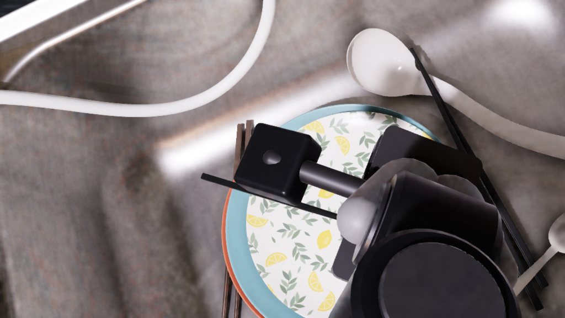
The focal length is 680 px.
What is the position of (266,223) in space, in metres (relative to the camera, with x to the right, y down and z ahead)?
(-0.015, 0.060, 0.629)

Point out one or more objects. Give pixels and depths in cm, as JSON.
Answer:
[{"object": "white spoon", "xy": [380, 64], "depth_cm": 66.8}, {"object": "black thin utensil", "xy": [489, 185], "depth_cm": 60.3}, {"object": "black chopstick", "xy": [448, 124], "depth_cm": 62.1}, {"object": "brown chopstick", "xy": [239, 128], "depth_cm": 68.7}, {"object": "hose", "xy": [230, 81], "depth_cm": 60.6}]

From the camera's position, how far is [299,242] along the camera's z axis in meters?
0.619

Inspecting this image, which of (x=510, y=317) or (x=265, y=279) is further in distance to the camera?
(x=265, y=279)

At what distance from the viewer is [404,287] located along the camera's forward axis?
0.238m

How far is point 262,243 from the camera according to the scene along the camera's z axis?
2.039 feet

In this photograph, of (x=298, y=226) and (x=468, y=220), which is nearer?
(x=468, y=220)

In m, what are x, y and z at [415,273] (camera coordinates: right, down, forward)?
(0.047, 0.041, 0.242)

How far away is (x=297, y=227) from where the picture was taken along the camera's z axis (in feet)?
2.049

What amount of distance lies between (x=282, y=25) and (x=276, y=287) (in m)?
0.235

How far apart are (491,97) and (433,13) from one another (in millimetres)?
99

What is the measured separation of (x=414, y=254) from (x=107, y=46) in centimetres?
39.1

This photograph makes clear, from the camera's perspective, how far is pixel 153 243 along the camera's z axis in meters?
0.678

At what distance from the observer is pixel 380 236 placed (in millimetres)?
290

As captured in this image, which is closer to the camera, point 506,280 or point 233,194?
point 506,280

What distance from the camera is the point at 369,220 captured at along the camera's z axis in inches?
12.08

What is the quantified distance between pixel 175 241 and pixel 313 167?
312mm

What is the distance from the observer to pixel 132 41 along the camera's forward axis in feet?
1.857
